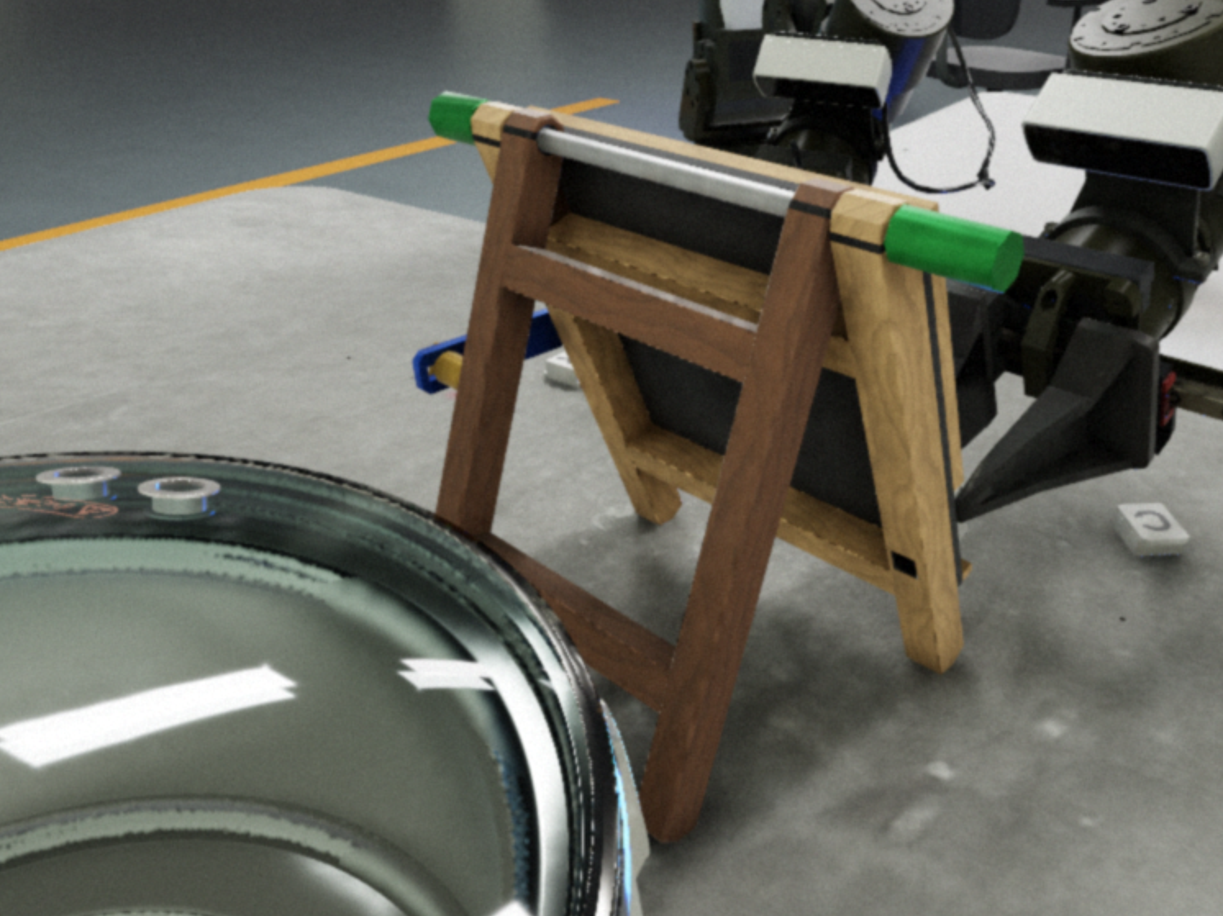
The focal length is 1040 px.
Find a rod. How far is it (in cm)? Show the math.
Pixel: (979, 256)
Opposite edges: (887, 231), (1021, 265)
Span in pixels = sqrt((1021 - 887)^2 + (265 - 231)^2) = 138 px
Real span: about 3.3 cm
Distance = focal length * real span / span in pixels = 1040 * 3.3 / 138 = 24.9 cm
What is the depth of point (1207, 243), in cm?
40.9
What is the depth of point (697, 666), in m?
0.297
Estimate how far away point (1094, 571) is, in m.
0.450
